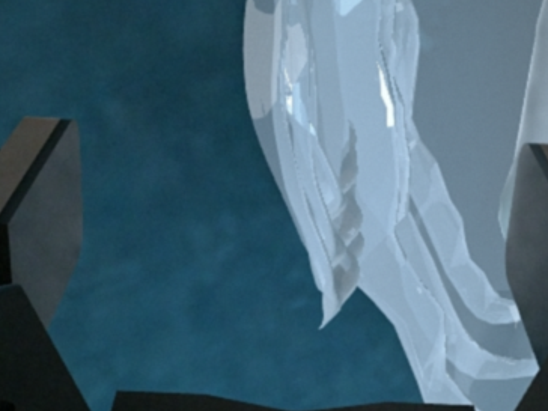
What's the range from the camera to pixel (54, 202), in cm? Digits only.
14.0
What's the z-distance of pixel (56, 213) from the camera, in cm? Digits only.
14.2
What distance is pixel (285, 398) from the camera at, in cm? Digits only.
34.7
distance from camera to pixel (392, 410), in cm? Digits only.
9.1
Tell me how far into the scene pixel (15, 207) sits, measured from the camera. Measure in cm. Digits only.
12.2
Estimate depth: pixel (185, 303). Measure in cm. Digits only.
31.4
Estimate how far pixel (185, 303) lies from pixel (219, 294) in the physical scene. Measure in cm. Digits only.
1.1
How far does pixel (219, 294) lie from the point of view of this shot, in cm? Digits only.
31.9
